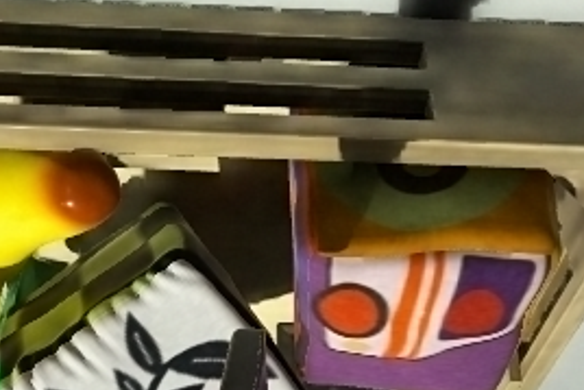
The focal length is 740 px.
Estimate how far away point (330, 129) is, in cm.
19.4
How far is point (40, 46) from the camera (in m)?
0.22
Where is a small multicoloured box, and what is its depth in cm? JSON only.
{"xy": [395, 277], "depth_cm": 19.5}
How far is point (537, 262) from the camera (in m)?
0.19
